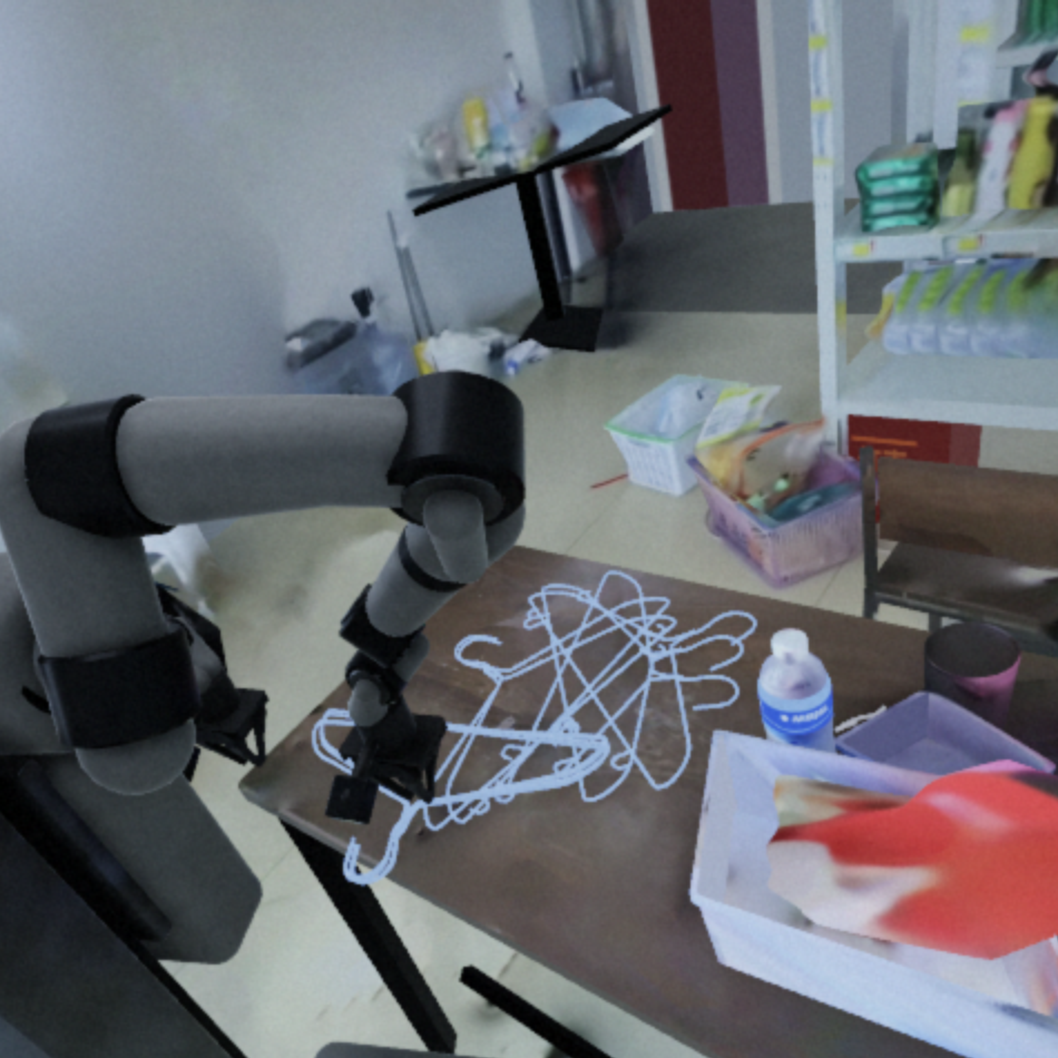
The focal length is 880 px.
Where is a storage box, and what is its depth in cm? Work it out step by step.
Pixel: (905, 878)
Opposite edges: (858, 1015), (950, 773)
Size in pixels = sqrt((950 - 858)^2 + (1015 - 773)^2) = 259 px
True size ≈ 22.2 cm
Depth = focal length * true size / size in pixels = 880 * 22.2 / 259 = 75.4 cm
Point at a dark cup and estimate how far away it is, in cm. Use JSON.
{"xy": [983, 682], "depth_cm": 88.7}
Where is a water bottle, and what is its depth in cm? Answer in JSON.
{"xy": [802, 698], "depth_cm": 83.6}
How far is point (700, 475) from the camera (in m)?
2.486
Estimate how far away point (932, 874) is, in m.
0.708
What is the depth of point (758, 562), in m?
2.454
